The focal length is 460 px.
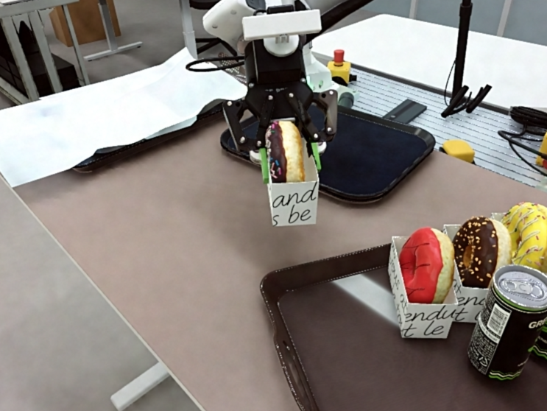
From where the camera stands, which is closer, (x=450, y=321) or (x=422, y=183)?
(x=450, y=321)

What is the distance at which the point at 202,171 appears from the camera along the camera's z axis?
812 mm

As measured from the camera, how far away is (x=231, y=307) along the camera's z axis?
1.839 feet

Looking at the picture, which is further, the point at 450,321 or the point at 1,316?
the point at 1,316

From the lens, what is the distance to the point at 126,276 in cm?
61.0

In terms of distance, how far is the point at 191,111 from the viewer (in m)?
1.004

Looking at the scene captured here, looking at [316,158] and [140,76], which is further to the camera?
[140,76]

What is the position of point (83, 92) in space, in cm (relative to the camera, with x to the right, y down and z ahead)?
(-43.3, -25.7, 104.8)

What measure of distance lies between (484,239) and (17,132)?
81.1 cm

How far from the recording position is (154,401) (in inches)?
55.87

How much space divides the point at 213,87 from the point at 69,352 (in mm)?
1098

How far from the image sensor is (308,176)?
1.844 ft

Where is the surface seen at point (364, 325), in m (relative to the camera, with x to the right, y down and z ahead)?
(0.104, 0.138, 0.526)

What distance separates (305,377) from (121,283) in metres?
0.275

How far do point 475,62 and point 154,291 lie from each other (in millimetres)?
1452

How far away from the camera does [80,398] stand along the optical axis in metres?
1.437

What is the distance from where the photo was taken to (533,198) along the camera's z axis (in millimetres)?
713
